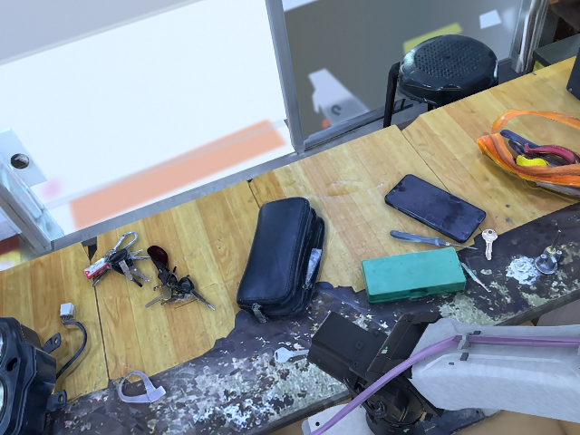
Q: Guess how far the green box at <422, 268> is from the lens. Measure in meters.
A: approx. 0.834 m
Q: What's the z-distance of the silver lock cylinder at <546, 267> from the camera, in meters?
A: approx. 0.836 m
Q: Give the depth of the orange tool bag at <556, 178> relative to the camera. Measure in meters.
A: approx. 0.865 m
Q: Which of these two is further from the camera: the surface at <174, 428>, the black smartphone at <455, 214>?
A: the black smartphone at <455, 214>
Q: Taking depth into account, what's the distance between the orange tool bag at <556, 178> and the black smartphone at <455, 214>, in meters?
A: approx. 0.167 m
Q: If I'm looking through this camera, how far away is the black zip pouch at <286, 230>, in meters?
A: approx. 0.889 m
